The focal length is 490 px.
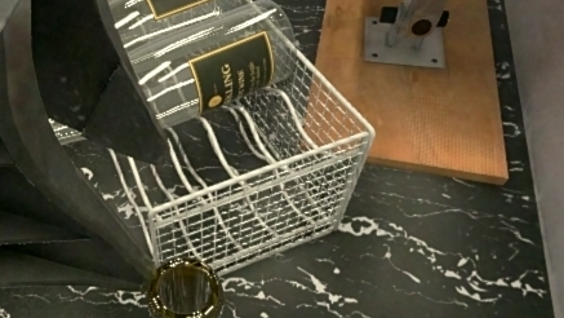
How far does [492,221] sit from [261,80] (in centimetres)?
29.5

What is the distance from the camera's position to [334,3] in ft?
2.66

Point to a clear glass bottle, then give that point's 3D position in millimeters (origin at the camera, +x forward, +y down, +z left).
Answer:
[247,44], at (459, -101, 37)

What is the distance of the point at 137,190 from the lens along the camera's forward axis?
553 millimetres

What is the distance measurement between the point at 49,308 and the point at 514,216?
49.7cm

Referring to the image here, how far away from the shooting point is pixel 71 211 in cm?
12.9

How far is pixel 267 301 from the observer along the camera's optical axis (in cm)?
48.8

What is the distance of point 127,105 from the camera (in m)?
0.20

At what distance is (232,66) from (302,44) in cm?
32.3

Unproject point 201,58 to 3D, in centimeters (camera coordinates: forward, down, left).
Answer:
(44.1, -8.7, 7.5)

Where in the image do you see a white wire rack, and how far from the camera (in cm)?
(360,157), 46.1 cm

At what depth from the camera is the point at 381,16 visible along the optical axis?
721 mm

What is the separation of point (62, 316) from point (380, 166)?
396 millimetres

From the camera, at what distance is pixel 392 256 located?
0.54 metres

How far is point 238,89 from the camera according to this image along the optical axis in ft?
1.55

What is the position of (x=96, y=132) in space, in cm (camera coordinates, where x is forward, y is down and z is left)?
(21.3, -1.3, 8.5)
